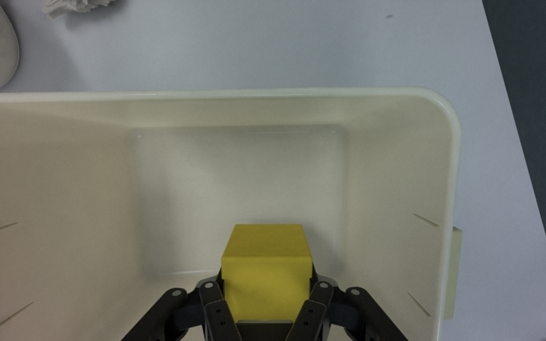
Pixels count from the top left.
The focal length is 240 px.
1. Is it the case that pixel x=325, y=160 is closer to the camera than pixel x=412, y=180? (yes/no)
No.
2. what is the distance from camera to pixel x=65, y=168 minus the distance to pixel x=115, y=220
-0.049 meters.
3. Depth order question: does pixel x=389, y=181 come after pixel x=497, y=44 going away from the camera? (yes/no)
No.
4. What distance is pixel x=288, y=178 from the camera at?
0.246 meters.
